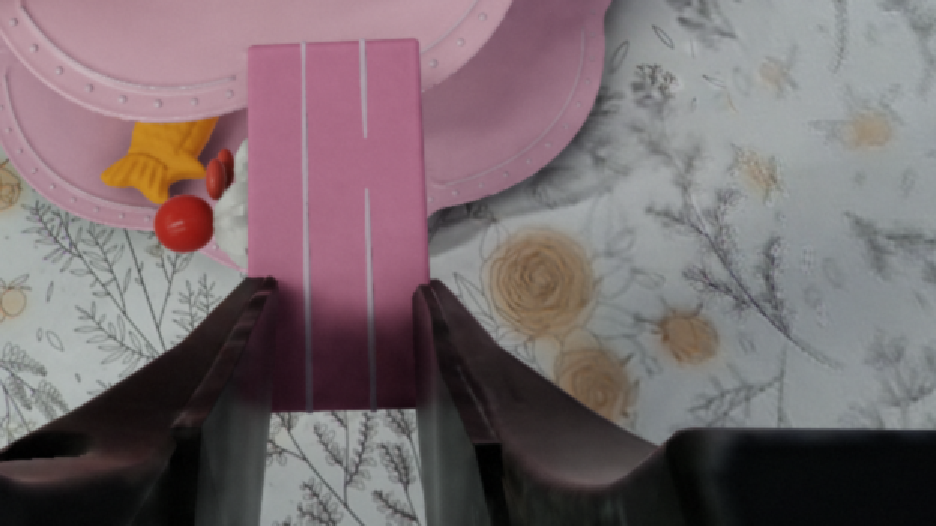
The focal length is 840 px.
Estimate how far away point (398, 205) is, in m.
0.15
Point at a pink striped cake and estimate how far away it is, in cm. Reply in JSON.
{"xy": [341, 206], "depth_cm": 14.6}
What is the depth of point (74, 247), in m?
0.32
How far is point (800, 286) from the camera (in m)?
0.30
